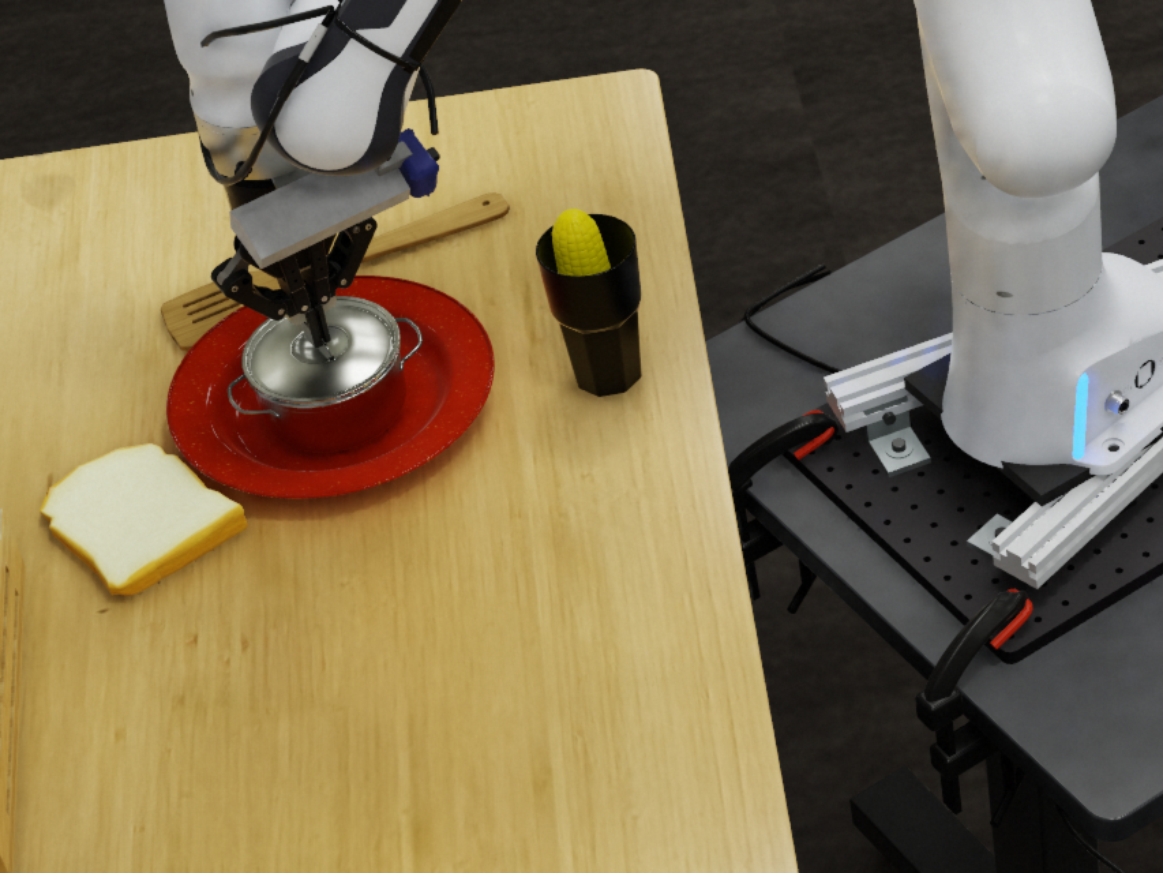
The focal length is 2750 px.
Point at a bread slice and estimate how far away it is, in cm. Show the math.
Position in the image: (147, 532)
Endpoints: (72, 552), (197, 476)
Apparent size = √((197 − 72)² + (552 − 476)²) = 146 px
Actual size ≈ 10.7 cm
Depth = focal length × actual size ÷ apparent size = 2750 × 10.7 ÷ 146 = 201.5 cm
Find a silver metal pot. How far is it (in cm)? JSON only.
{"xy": [364, 422], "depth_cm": 208.1}
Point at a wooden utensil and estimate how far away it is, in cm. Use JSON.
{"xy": [486, 203], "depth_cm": 230.7}
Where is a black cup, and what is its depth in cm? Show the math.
Position in the image: (606, 332)
Endpoints: (553, 317), (640, 294)
Apparent size = √((640 − 553)² + (317 − 294)²) = 90 px
Actual size ≈ 6.7 cm
Depth = focal length × actual size ÷ apparent size = 2750 × 6.7 ÷ 90 = 204.7 cm
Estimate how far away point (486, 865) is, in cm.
178.7
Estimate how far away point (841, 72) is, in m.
3.823
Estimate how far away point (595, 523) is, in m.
2.012
